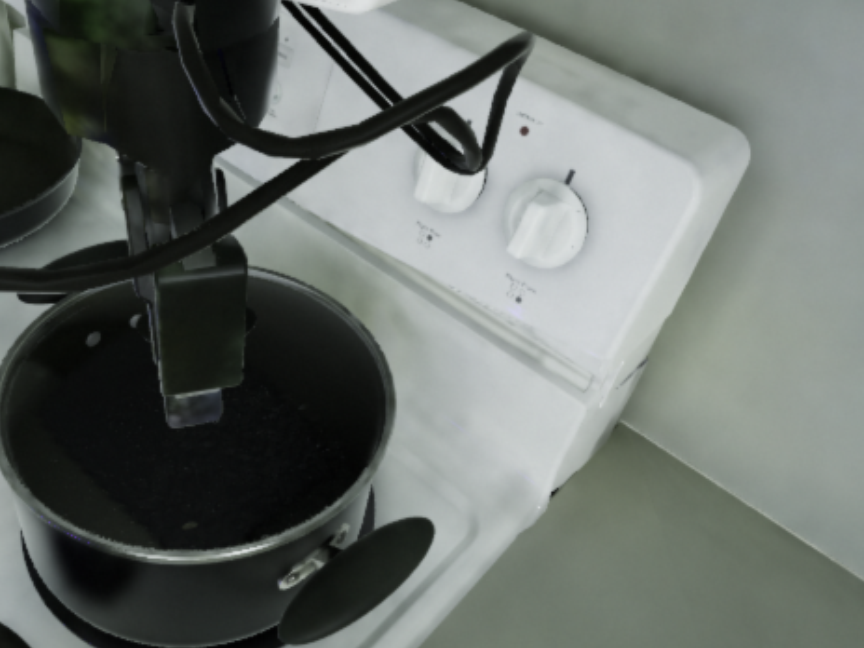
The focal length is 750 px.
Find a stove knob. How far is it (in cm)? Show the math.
Position in the image: (548, 205)
Edge pixels: (544, 178), (544, 267)
Size in pixels = 267 - 178 = 89 px
Real size ≈ 5.3 cm
Depth = focal length * real size / size in pixels = 750 * 5.3 / 89 = 44.7 cm
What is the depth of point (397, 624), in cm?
46.4
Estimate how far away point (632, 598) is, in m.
0.497
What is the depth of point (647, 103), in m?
0.449
